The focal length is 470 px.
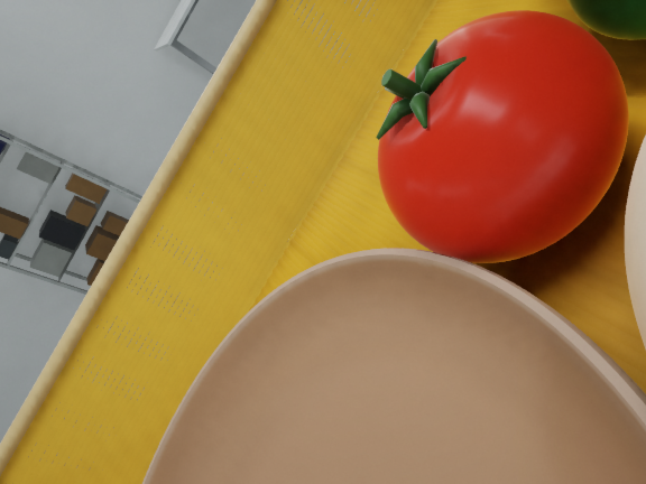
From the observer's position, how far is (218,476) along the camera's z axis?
18.3 centimetres

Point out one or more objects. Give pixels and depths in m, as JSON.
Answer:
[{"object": "red tomato", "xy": [495, 131], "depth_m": 0.089}]

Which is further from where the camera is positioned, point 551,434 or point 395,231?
point 395,231

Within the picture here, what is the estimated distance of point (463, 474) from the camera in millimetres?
111

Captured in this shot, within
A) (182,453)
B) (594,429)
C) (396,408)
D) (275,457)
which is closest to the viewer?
(594,429)

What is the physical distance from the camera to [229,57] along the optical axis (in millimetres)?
225

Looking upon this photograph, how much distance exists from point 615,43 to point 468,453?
0.12 metres

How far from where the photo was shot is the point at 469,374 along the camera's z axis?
0.12 m

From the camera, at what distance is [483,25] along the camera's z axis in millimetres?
101

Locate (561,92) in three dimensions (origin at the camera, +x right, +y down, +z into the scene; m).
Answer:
(0.045, -0.028, 0.087)

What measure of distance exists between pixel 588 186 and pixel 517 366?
42mm

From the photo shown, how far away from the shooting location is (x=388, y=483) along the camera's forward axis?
0.13m

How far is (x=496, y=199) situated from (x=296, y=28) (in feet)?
0.56

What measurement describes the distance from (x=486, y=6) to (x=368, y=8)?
0.06 meters

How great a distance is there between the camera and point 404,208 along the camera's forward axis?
0.11 meters

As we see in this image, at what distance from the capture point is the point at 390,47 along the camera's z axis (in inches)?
8.90

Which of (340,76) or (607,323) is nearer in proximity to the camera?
(607,323)

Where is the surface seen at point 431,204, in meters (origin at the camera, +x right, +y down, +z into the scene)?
(0.023, -0.008, 0.101)
